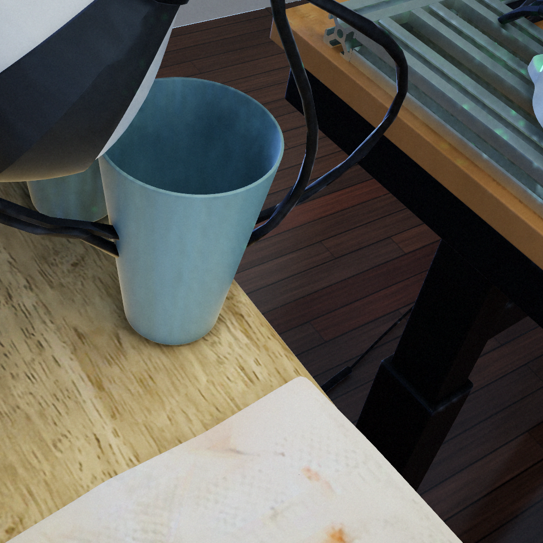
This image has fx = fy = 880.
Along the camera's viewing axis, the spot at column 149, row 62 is 283 millimetres out.
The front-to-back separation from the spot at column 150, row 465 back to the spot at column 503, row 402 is 1225 millimetres.
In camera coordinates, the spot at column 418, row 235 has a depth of 1934 millimetres.
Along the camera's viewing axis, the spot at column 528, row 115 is 750 millimetres out.
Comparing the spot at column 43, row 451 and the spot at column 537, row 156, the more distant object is the spot at column 537, row 156.
